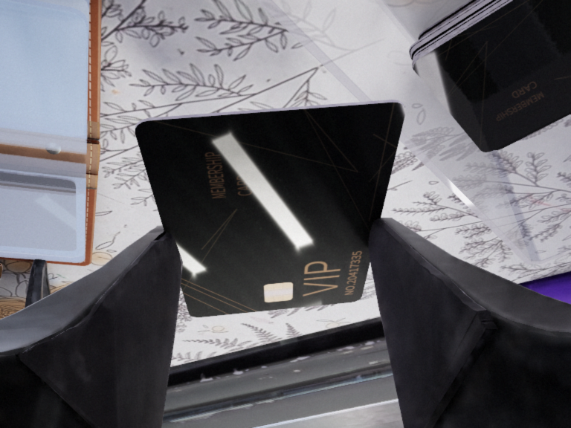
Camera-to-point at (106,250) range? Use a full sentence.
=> By my estimate, the point at (106,250) is 28.2 centimetres from the camera.
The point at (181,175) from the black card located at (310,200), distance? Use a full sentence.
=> The distance of the point at (181,175) from the black card located at (310,200) is about 3.1 centimetres.
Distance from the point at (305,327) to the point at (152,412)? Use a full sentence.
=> The actual distance between the point at (152,412) and the point at (305,327) is close to 25.5 centimetres.
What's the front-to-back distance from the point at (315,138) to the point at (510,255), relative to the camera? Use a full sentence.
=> Relative to the camera, the point at (510,255) is deeper than the point at (315,138) by 19.7 centimetres.
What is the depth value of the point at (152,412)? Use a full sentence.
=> The point at (152,412) has a depth from the camera of 12.1 centimetres.
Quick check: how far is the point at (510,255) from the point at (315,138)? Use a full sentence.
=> The point at (510,255) and the point at (315,138) sit about 23.3 centimetres from each other.
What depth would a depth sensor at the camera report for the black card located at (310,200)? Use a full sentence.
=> Seen from the camera, the black card located at (310,200) lies at a depth of 13.6 centimetres.
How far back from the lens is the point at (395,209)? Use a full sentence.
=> Relative to the camera, the point at (395,209) sits at a depth of 27.2 centimetres.
